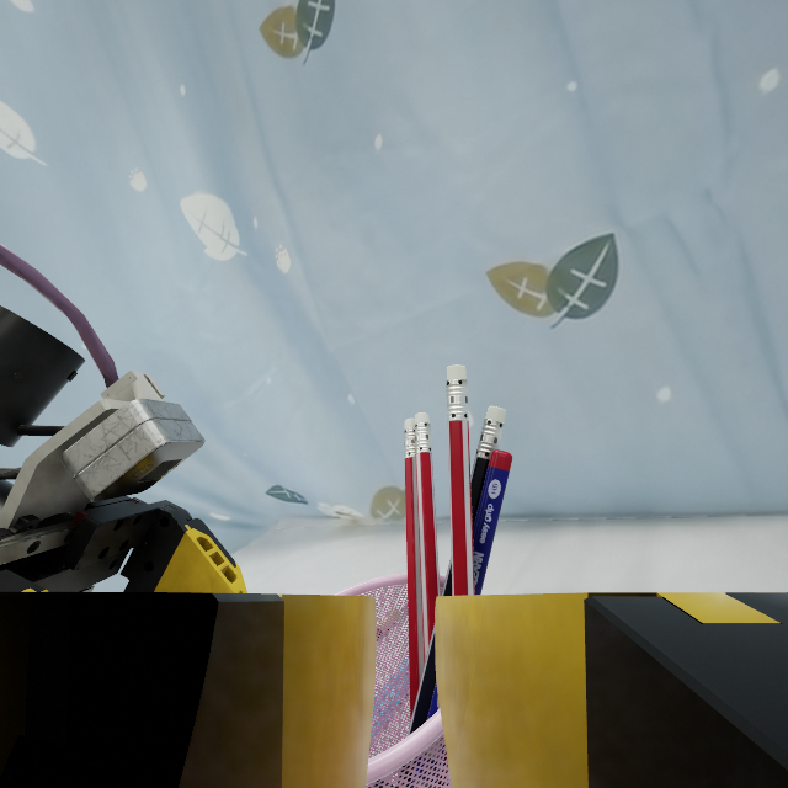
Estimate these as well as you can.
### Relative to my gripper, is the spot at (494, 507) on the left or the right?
Hmm, right.

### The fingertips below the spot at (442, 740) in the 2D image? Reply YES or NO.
NO.

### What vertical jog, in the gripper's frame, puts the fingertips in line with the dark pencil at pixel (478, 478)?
You'd move 0.7 in up.

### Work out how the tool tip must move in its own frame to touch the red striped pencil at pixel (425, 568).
It's 0.4 in right, 0.7 in down and 3.6 in forward.

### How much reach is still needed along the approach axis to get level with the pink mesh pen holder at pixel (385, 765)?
1.1 in.

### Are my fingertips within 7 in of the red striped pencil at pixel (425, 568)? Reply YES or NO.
YES

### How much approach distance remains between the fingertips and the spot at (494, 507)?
2.7 in forward.

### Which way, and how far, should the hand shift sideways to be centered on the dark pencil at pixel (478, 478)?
Around 1.1 in right.

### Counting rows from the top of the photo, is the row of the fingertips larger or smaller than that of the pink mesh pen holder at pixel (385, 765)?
The row number is smaller for the fingertips.

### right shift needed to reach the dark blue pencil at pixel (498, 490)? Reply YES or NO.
YES

